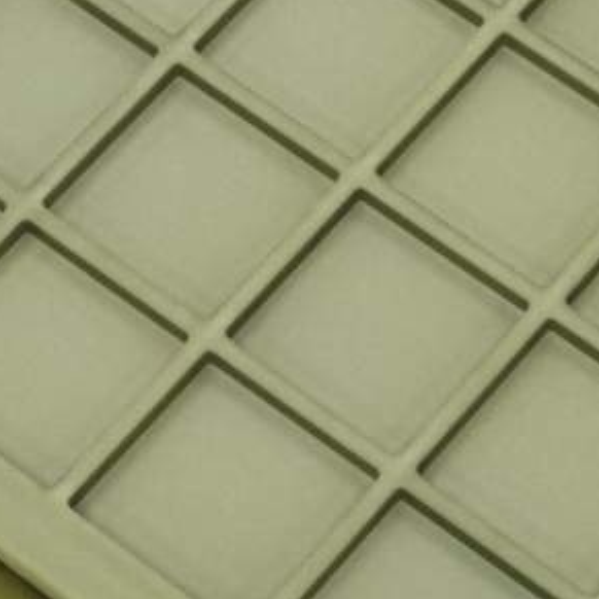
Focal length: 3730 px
Measure the straight-line distance from the surface at <258, 143> to the surface at <285, 73>.

Roughly 1.1cm.

Work out how far the surface at <369, 114> is from the camera's viewpoint.

Roughly 47.0cm.

Depth estimate for the surface at <136, 497>, please.

Roughly 44.5cm.

Distance of the surface at <369, 114> relative to the surface at <558, 462>?

Roughly 5.4cm.

How far away from the viewer does the surface at <285, 73> sit?

Roughly 47.3cm.

In this picture, how far from the camera is the surface at <258, 143>?

Roughly 46.8cm.

Range to the surface at <7, 134>?

Roughly 46.9cm.

